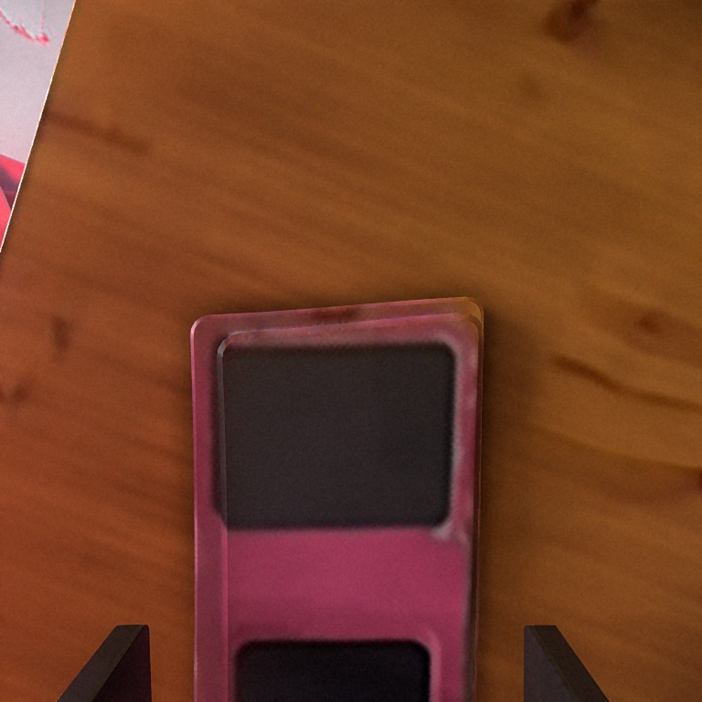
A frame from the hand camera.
Along the viewing direction, how far away is the pink rectangular slab at (390,596)?
Answer:
12.0 cm
The point at (205,377) closer than 6.4 cm to the lens?
Answer:
nope
Compute the depth of the point at (281,578) in camera coordinates.
Answer:
11.9 cm
the camera and the point at (198,561) less than 20 cm apart?
Answer:
yep
Give me the range from the camera to the point at (291,513).
Answer:
11.7 cm
Determine whether the point at (359,664) is positioned farther from the camera than the point at (0,230).
Answer:
nope
depth of the point at (243,534)
Answer:
11.8 cm
Roughly how far is the pink rectangular slab at (390,596) from the point at (205,377) in the actual scene?
Answer:
7.6 cm
